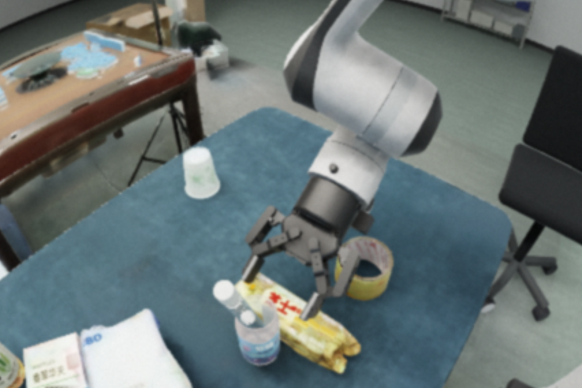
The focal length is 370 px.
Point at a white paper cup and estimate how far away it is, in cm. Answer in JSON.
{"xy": [198, 174], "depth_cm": 70.7}
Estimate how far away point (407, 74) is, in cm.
35.9
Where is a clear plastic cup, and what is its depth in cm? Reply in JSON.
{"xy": [254, 340], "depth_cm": 42.9}
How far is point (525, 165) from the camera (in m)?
1.286
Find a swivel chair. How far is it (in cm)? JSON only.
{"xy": [578, 97], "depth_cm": 115.0}
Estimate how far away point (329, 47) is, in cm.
33.8
